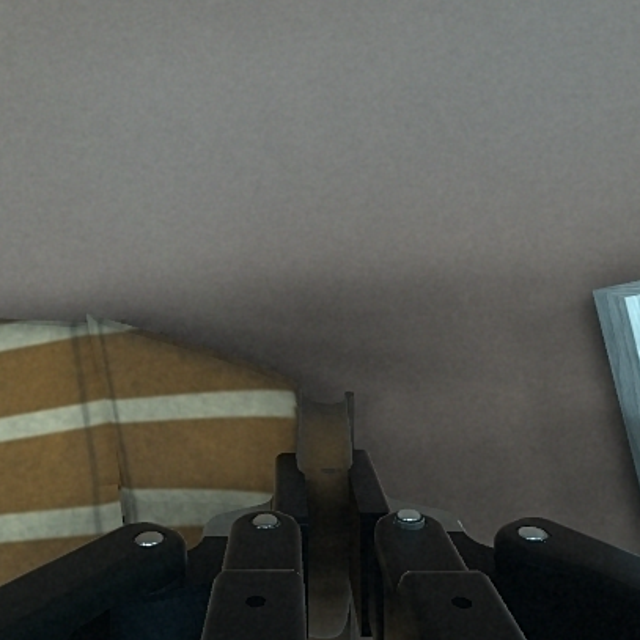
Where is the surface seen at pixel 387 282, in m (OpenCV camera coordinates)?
(0.020, -0.012, 0.189)

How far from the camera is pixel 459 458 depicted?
0.20 metres

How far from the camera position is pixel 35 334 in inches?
7.22

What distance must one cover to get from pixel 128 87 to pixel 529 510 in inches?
6.81

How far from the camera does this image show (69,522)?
0.19m

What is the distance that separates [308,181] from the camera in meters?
0.18

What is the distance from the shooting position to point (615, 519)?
19.8 centimetres

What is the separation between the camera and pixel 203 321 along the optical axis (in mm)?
192

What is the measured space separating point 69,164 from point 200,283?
0.06m

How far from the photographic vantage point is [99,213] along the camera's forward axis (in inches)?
7.37

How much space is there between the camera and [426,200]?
0.609ft

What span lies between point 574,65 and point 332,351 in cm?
11.1

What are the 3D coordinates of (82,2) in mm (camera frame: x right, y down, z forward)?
(-74, -98, 178)

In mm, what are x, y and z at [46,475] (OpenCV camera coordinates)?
(-79, 43, 186)

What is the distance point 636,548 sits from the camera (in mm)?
200
